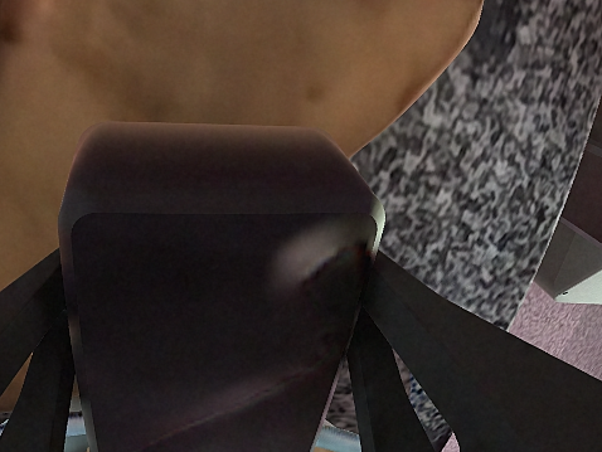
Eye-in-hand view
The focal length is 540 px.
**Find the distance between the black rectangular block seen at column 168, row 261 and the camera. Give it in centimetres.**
About 8 cm

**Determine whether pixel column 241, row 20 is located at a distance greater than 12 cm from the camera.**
Yes

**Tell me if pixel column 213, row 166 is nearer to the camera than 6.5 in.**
Yes

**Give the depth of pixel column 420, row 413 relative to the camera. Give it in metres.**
About 0.36 m

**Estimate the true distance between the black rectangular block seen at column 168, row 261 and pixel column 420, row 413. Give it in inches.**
About 13 in

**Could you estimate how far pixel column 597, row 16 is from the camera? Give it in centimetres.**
About 27 cm

